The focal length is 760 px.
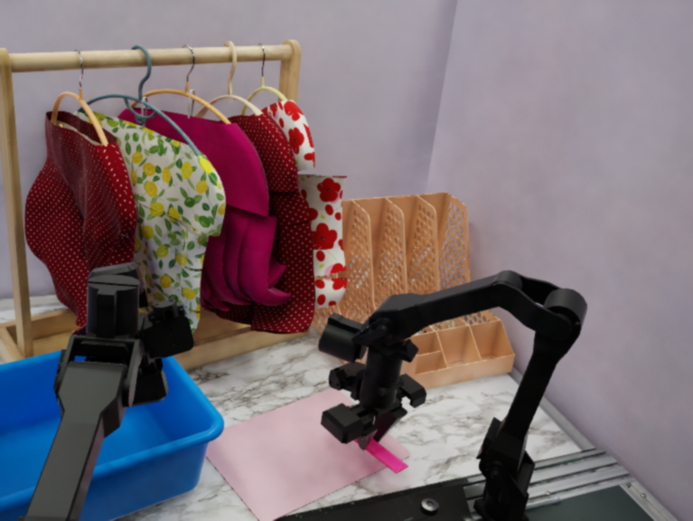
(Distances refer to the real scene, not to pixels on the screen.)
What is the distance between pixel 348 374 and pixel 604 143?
1.974 ft

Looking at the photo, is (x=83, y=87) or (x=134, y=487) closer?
(x=134, y=487)

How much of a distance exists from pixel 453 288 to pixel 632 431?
0.491m

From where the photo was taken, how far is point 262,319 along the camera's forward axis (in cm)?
136.5

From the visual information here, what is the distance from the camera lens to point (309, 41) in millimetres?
1598

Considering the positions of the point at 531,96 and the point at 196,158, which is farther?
the point at 531,96

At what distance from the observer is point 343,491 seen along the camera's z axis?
1.218m

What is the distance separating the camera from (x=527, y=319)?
1012 mm

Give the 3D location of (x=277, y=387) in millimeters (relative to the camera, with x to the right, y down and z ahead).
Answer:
(-131, 242, 1445)

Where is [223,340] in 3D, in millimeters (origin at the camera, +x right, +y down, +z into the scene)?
(-240, 156, 1482)

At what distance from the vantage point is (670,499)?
1262 mm

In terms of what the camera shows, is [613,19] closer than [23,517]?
No

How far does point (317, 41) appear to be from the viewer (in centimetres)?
160.5

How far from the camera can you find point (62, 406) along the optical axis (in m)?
0.768

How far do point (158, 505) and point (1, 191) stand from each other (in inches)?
28.86

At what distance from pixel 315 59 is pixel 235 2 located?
0.212m

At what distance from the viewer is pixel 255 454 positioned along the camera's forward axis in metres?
1.267
